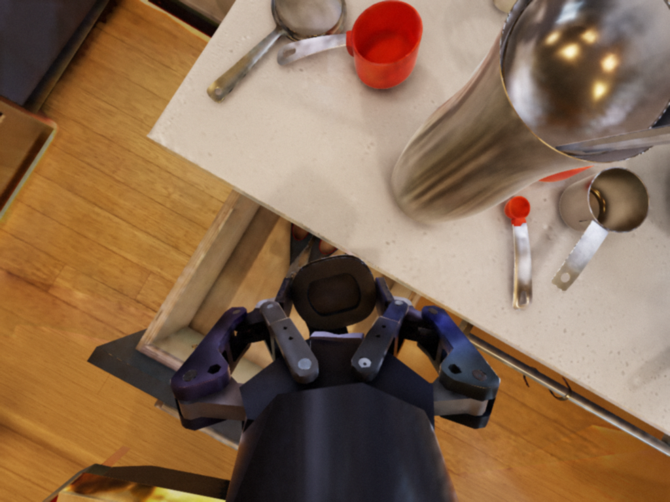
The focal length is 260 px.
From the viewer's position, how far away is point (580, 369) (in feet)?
0.863

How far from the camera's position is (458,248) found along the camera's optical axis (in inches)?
10.31

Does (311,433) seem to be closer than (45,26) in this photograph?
Yes

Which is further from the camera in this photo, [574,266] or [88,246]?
[88,246]

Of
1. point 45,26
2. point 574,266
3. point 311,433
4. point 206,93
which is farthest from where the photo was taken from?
point 45,26

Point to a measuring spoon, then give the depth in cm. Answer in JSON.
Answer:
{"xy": [517, 214], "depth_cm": 26.4}

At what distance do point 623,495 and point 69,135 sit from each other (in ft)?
9.727

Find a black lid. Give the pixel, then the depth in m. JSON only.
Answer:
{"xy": [321, 300], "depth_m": 0.198}

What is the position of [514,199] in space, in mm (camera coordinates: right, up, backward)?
(180, 51, -260)

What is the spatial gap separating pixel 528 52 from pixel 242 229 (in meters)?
0.353

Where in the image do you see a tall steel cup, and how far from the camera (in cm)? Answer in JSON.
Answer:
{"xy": [476, 154], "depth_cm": 13.7}

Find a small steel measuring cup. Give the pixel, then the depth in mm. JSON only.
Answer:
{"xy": [612, 199], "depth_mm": 265}

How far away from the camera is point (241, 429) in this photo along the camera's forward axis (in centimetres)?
27.6

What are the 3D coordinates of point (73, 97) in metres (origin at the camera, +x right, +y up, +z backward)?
(-1.143, 0.671, -1.136)

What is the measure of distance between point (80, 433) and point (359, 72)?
5.338 feet

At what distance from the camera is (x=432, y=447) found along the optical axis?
0.249ft

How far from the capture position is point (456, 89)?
27.1 centimetres

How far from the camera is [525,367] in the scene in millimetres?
334

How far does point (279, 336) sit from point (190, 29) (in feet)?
5.316

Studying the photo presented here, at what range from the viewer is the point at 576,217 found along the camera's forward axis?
0.251 m

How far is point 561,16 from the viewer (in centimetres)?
11.8

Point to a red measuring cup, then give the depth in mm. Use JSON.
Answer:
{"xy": [396, 24], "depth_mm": 249}
